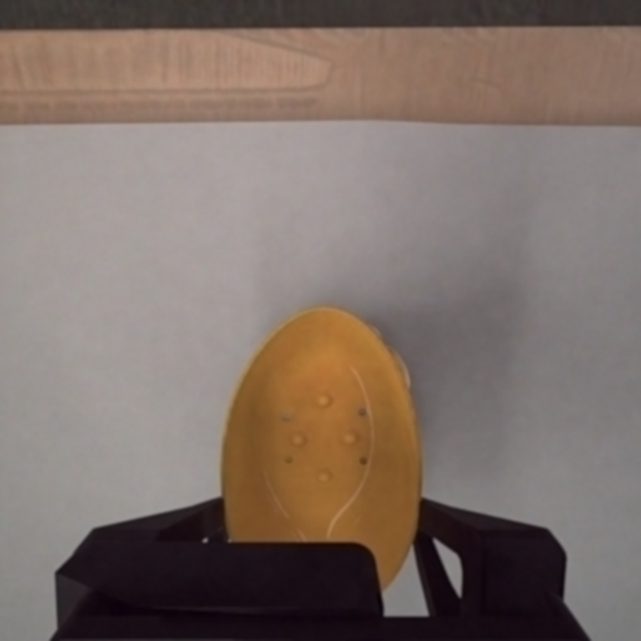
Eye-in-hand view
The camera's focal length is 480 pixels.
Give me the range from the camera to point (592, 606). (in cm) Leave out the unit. 29.7
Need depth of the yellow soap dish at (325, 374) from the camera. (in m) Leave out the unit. 0.196
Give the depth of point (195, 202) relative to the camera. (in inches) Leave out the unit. 8.8
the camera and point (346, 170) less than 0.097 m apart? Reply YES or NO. NO
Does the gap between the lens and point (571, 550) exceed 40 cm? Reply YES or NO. NO
